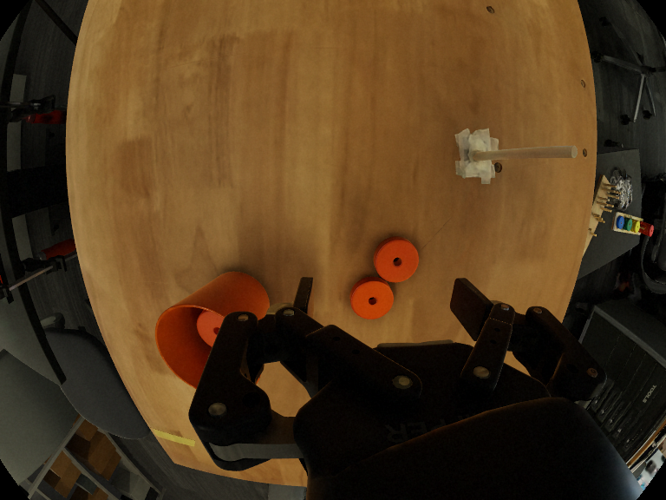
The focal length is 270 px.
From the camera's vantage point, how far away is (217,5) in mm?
153

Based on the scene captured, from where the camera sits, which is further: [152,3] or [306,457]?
[152,3]

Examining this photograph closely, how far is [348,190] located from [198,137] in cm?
13.2

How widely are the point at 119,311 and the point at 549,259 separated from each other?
48.3cm

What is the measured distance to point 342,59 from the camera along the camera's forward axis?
174 millimetres

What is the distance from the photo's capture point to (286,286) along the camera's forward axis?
230 mm

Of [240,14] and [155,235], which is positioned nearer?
[240,14]

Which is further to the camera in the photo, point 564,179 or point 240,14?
point 564,179

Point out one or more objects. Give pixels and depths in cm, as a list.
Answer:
- taped stick (471, 161): 19.6 cm
- orange disc (399, 267): 21.4 cm

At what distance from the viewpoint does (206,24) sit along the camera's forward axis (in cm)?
15.9

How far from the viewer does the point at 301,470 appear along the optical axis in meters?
0.330

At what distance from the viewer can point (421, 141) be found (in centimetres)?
19.4

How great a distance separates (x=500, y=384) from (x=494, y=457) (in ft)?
0.176

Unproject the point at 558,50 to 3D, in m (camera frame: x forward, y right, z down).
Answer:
(0.156, 0.236, -0.208)

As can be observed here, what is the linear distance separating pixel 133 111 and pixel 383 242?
0.846ft

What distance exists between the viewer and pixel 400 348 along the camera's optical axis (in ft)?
0.295

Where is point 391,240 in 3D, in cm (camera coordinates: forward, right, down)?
(20.7, 4.5, -0.7)

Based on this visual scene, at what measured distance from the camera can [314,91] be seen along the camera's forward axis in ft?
0.598
